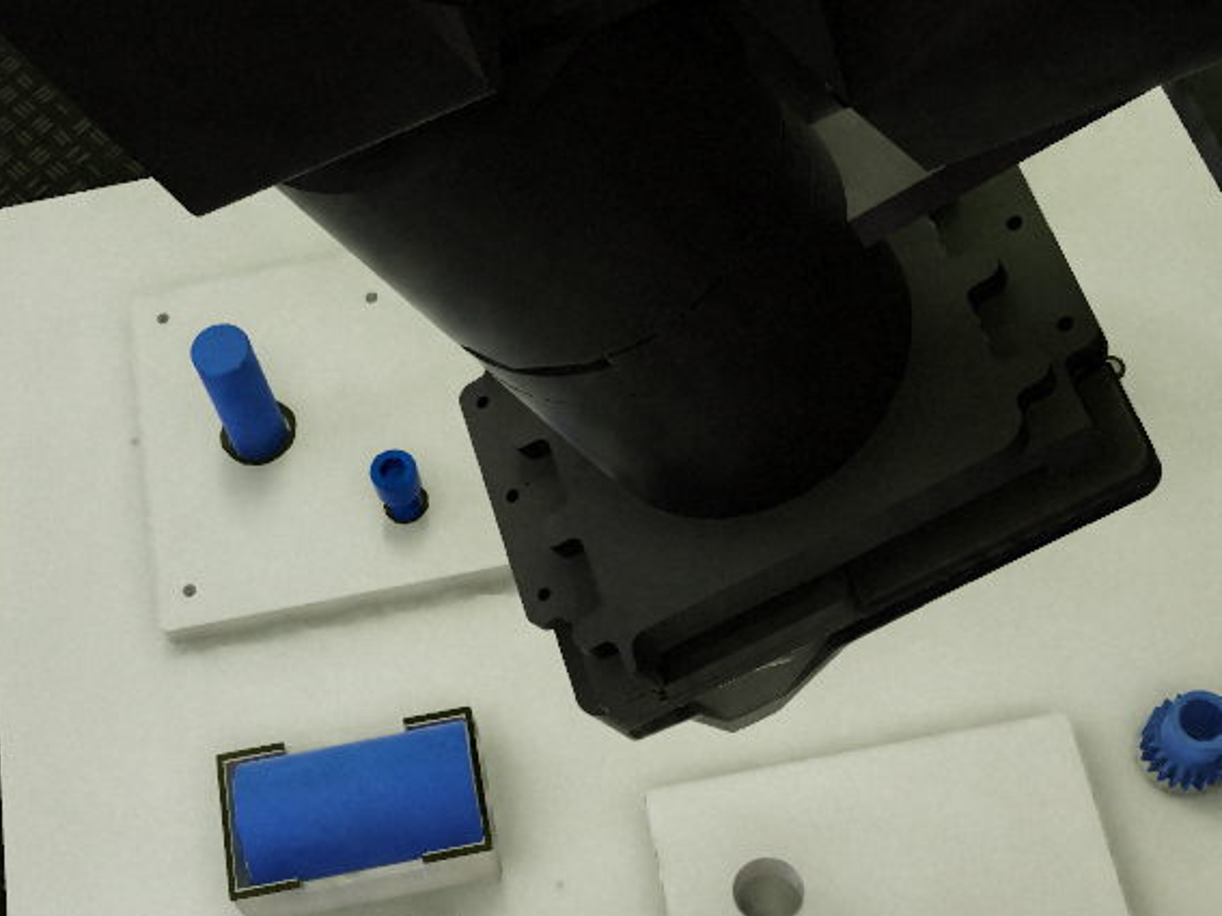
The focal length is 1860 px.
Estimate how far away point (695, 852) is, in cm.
45.3
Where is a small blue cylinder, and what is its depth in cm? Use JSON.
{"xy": [397, 483], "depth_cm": 48.7}
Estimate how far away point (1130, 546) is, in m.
0.487
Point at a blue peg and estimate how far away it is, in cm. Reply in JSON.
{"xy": [246, 384], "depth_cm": 48.7}
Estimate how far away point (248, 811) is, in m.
0.449
